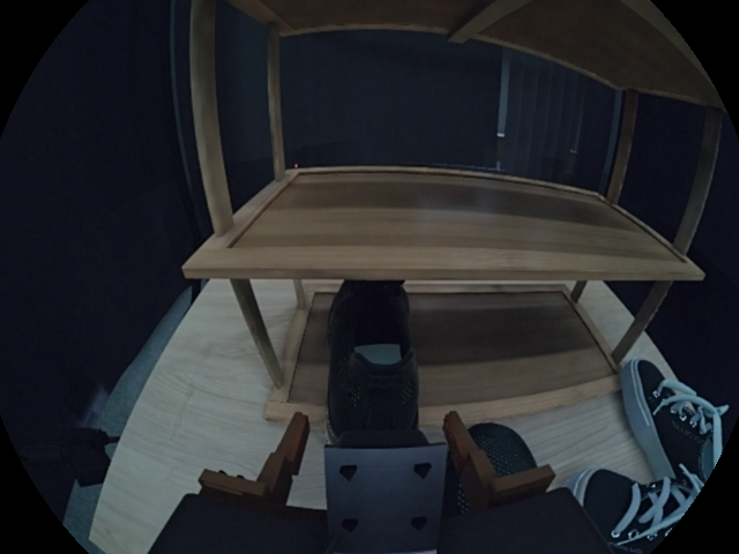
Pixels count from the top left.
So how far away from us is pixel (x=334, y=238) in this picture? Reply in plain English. Its depth is about 157 mm.
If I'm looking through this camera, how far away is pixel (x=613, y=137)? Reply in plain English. I'd estimate 889 mm.
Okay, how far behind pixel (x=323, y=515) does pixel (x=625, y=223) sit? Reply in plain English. by 150 mm
